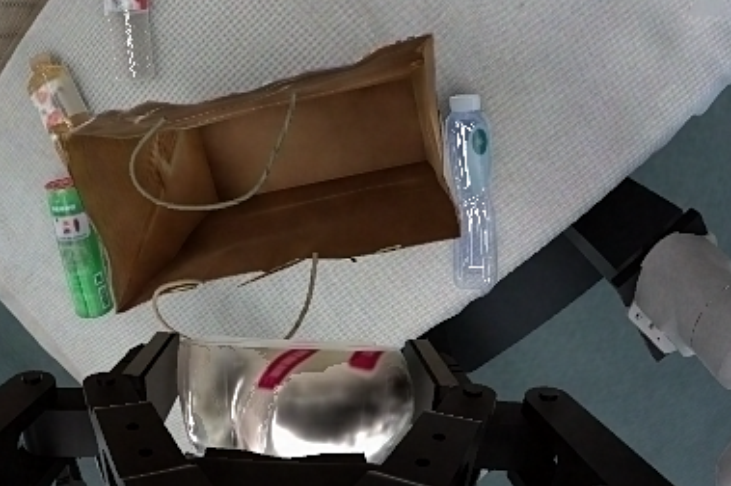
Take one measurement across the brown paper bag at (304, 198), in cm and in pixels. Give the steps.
Actual size ≈ 29.8 cm
Edge pixels: (102, 246), (449, 164)
Apparent size = √((449 − 102)² + (246 − 164)²) = 357 px
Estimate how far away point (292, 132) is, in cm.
56.3
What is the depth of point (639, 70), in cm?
47.5
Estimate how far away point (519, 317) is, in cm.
120.4
